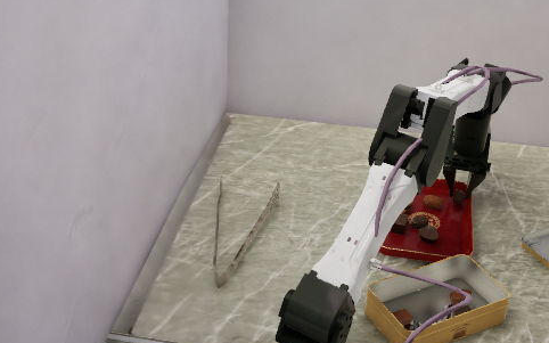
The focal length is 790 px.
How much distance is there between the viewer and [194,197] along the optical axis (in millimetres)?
1474

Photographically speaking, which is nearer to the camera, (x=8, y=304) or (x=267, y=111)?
(x=8, y=304)

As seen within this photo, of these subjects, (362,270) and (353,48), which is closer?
(362,270)

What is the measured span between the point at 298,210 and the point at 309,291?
435mm

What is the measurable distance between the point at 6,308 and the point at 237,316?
1.547 ft

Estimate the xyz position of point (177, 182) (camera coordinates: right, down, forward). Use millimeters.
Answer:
(-179, 21, 1451)

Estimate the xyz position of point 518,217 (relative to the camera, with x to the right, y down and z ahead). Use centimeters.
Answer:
(44.5, 8.3, 145.4)

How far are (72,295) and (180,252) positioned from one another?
1.198 ft

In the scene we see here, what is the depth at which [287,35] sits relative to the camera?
5.412ft

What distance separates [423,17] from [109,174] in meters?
0.793

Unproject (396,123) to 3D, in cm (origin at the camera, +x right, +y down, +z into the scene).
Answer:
(17.2, -6.7, 111.9)

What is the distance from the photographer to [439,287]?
127.7cm

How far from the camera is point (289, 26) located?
5.377 ft

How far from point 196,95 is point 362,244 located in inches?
22.22

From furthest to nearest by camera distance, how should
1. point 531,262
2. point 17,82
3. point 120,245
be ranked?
1. point 531,262
2. point 120,245
3. point 17,82

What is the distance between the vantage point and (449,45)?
1597 mm

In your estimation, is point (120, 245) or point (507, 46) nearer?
point (120, 245)

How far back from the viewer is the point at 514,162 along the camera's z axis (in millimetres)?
1616

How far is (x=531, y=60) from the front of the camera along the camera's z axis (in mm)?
1584

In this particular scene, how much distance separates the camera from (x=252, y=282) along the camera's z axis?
1278mm

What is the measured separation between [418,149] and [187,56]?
1.581ft

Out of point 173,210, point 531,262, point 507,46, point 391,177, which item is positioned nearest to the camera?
point 391,177

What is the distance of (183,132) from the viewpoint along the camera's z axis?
1.439 metres
